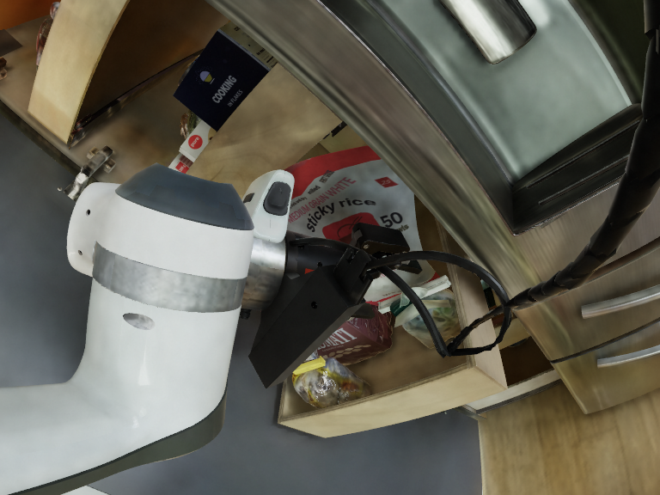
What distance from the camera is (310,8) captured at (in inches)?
7.45

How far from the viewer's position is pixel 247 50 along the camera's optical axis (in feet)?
1.12

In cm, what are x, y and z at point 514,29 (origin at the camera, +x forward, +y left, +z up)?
(25.2, -18.5, 21.8)

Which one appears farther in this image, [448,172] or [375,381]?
[375,381]

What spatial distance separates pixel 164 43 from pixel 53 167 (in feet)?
1.10

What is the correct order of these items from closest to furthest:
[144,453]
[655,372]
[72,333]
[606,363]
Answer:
[144,453], [72,333], [606,363], [655,372]

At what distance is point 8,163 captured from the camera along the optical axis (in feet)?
1.08

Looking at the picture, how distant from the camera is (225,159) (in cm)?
42.4

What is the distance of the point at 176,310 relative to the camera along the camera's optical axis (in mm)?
149

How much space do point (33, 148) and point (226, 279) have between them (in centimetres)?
49.9

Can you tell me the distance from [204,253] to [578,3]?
42.5cm

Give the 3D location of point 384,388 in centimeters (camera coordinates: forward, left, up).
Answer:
(48.2, -8.4, -21.8)

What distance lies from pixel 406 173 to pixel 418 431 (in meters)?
0.73

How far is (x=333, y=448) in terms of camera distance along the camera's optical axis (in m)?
0.55

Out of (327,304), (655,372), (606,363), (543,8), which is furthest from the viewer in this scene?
(655,372)

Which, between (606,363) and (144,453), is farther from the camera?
(606,363)

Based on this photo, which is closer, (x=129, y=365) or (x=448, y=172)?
(x=129, y=365)

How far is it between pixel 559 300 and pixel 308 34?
1.391 ft

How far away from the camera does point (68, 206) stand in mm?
396

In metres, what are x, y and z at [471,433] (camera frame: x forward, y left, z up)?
(0.949, -0.479, -0.630)

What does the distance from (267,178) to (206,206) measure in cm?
14.2

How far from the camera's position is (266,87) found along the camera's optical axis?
0.35 meters

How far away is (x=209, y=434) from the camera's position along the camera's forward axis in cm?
17.4
